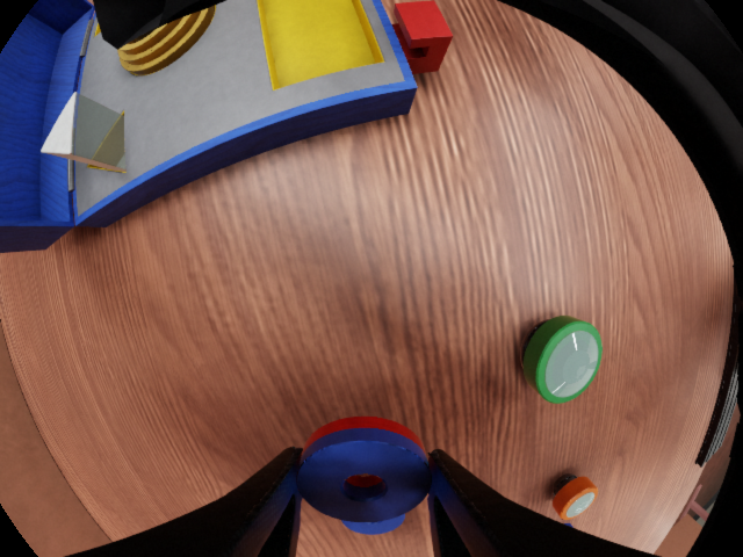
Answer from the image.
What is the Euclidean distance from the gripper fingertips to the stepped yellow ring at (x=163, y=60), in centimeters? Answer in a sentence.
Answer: From the fingertips, the distance to the stepped yellow ring at (x=163, y=60) comes to 19 centimeters.
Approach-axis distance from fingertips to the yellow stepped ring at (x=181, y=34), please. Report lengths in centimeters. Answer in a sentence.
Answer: For the fingertips to be even with the yellow stepped ring at (x=181, y=34), the arm must advance 4 centimeters.
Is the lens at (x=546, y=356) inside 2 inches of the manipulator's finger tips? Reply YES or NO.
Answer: NO.
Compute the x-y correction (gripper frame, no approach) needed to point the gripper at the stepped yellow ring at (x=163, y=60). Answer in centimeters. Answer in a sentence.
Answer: The alignment correction needed for the stepped yellow ring at (x=163, y=60) in the gripper's own frame is 9 centimeters left and 15 centimeters up.
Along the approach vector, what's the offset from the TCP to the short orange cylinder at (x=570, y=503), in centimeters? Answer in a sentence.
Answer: The forward distance from the fingertips along the approach axis to the short orange cylinder at (x=570, y=503) is 3 centimeters.
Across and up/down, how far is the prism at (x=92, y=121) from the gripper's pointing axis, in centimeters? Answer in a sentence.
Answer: The in-plane displacement from the gripper axis to the prism at (x=92, y=121) amounts to 12 centimeters left and 12 centimeters up.
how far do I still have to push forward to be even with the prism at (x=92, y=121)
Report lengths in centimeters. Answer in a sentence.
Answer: Ignoring sideways offset, the prism at (x=92, y=121) is ahead of the fingertips along the gripper's axis by 2 centimeters.
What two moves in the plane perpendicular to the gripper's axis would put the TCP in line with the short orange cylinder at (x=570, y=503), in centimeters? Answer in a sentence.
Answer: The alignment correction needed for the short orange cylinder at (x=570, y=503) in gripper coordinates is 13 centimeters right and 9 centimeters down.
